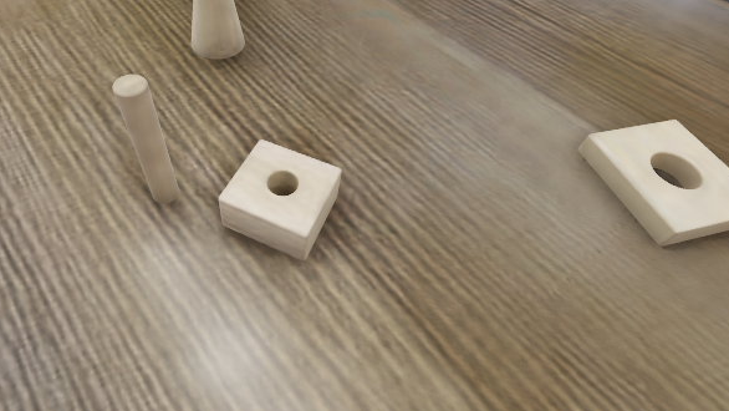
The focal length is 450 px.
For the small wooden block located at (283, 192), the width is 3.3 cm.
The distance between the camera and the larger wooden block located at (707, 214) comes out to 15.0 cm.
